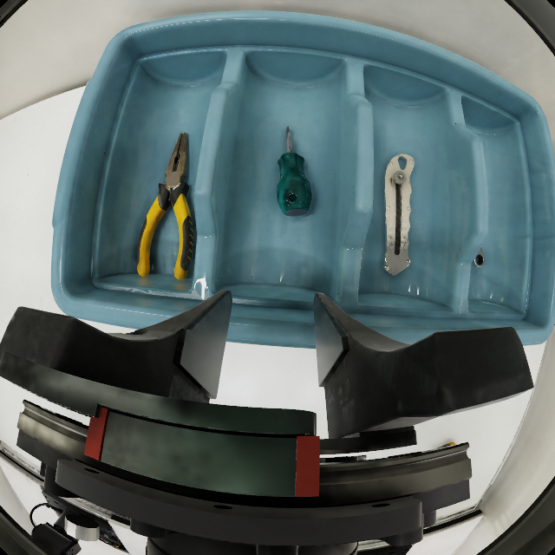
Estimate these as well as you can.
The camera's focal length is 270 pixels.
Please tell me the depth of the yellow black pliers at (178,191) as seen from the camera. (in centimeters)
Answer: 24.4
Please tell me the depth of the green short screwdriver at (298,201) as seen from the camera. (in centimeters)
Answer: 22.9
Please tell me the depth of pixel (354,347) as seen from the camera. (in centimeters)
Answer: 7.7
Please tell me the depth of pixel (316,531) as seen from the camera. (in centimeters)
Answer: 1.9
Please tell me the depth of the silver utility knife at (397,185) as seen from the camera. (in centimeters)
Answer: 25.6
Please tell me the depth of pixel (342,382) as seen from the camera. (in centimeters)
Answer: 9.0
